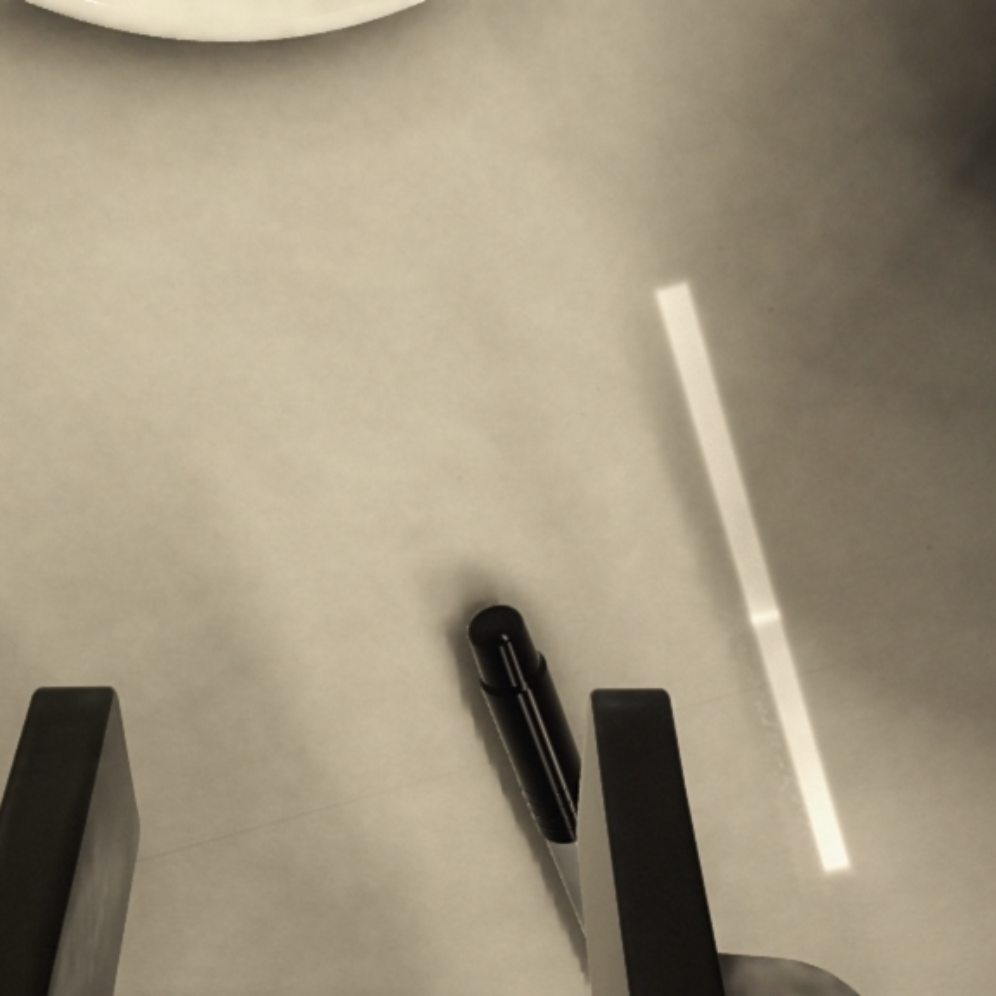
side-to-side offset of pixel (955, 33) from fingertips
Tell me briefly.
I'd say 77 mm right.
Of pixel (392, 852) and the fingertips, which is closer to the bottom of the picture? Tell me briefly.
Pixel (392, 852) is closer to the bottom edge than the fingertips.
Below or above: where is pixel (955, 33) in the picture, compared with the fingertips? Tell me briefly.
Pixel (955, 33) appears above the fingertips in the picture.
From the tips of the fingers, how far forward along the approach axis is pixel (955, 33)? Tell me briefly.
I'd say 99 mm.
